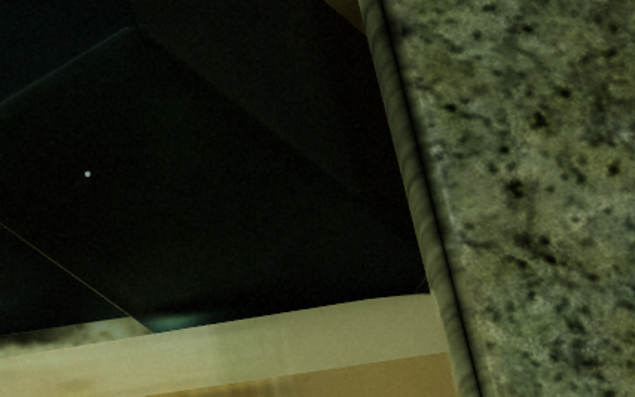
Measured in 3D, the distance from the spot at (278, 255) to the spot at (500, 37) is 0.13 m.
Looking through the camera, the spot at (269, 136) is about 1.51 m away.
Measured from the camera, the spot at (500, 37) is 1.58 m away.
